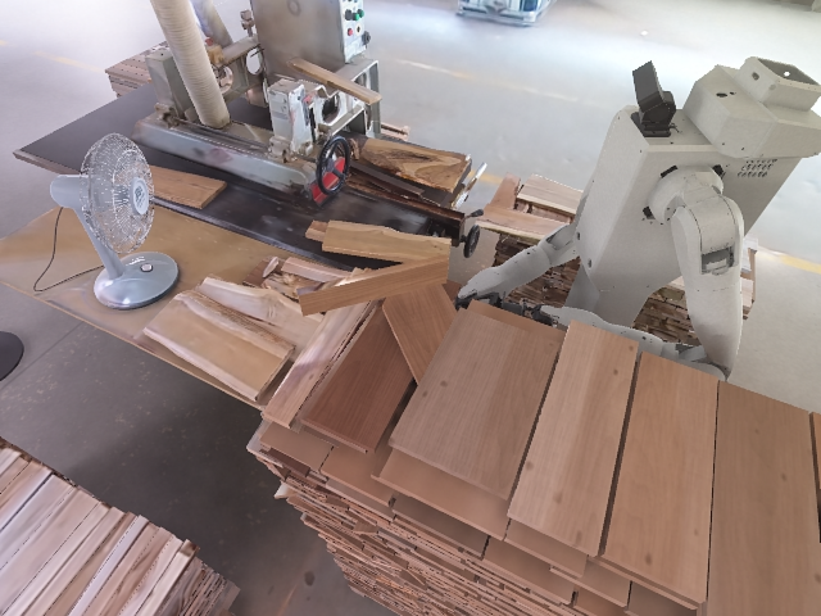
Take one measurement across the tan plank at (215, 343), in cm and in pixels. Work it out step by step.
Physical size ~ 21.1 cm
Edge pixels: (201, 368), (235, 311)
Apparent size = sqrt((235 - 201)**2 + (368 - 311)**2) = 66 px
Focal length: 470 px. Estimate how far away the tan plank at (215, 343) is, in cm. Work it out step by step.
Distance = focal length * physical size / apparent size = 470 * 21.1 / 66 = 150.3 cm
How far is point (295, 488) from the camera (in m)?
1.07
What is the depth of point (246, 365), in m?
1.39
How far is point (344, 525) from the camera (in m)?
1.11
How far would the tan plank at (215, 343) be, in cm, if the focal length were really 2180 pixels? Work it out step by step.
Distance = focal length * physical size / apparent size = 2180 * 21.1 / 66 = 696.9 cm
